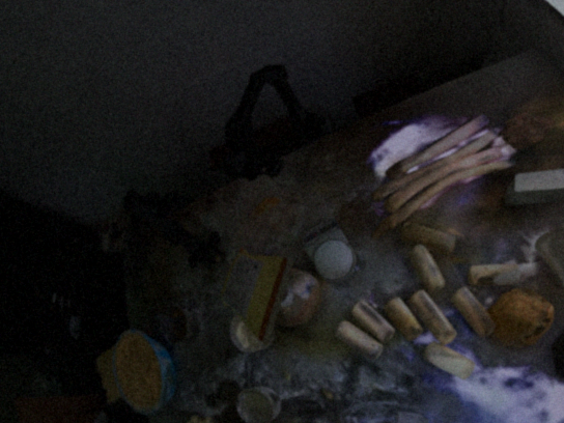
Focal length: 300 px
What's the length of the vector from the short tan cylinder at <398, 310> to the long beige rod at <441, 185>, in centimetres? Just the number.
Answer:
45.5
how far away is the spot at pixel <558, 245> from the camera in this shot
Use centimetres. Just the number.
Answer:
66.0
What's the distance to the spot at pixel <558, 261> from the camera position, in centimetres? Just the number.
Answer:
64.7
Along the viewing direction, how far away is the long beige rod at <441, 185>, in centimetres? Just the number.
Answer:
92.2
